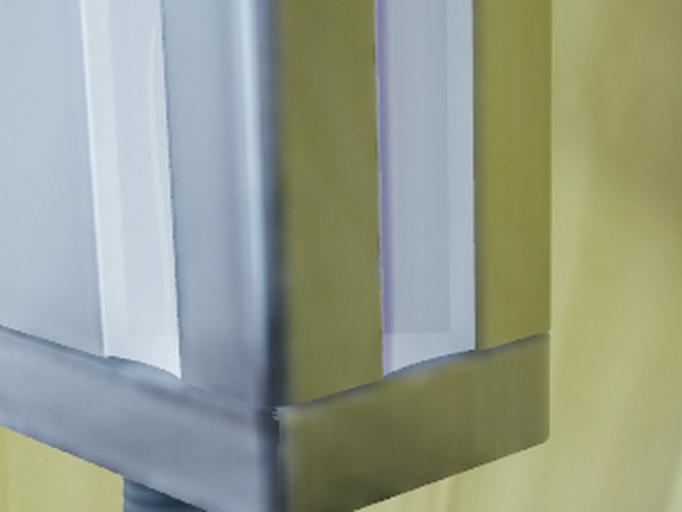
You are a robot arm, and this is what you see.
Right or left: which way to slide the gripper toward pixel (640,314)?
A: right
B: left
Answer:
A
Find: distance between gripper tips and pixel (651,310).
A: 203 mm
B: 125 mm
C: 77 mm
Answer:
B
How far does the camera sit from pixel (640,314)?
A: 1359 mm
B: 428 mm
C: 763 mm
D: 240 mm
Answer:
D
